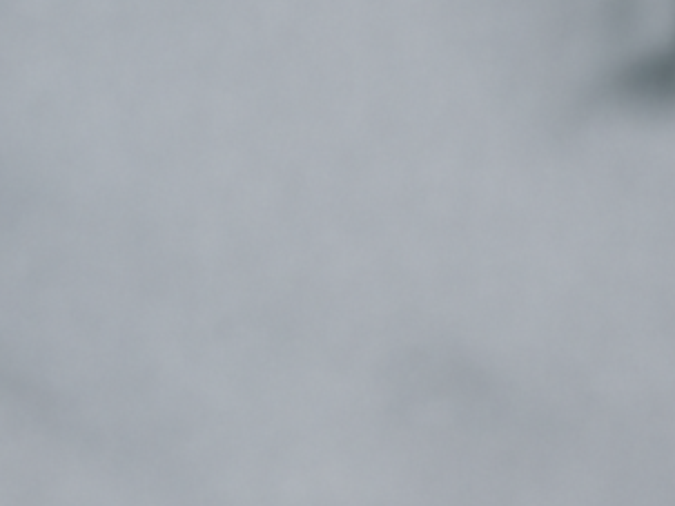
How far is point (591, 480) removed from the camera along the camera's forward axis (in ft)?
0.318

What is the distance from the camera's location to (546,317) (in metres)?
0.098

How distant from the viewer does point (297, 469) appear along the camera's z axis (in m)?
0.097

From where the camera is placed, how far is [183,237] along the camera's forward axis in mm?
98

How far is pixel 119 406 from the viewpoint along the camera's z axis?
98 millimetres

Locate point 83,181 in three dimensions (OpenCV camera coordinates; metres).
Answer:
(-0.015, -0.004, 0.098)

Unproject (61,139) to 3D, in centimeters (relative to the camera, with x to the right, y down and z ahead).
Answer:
(-1.6, -0.7, 9.9)

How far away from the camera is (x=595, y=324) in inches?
3.84

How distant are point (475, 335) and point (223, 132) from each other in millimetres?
19

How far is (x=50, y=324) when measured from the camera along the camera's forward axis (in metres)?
0.098

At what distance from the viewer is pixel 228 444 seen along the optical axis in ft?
0.320

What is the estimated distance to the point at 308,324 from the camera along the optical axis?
0.321 feet

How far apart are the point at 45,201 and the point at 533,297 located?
29 mm

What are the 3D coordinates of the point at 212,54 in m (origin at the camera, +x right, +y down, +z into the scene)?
(-0.007, -0.012, 0.099)
